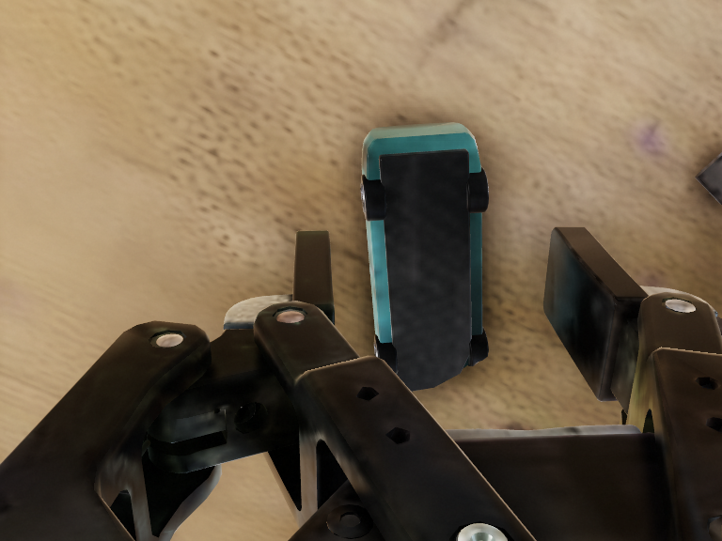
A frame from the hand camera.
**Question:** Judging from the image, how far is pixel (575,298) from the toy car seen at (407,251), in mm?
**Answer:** Approximately 41 millimeters

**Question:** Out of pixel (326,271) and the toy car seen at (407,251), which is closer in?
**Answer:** Pixel (326,271)

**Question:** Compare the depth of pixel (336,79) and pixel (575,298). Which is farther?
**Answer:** Pixel (336,79)

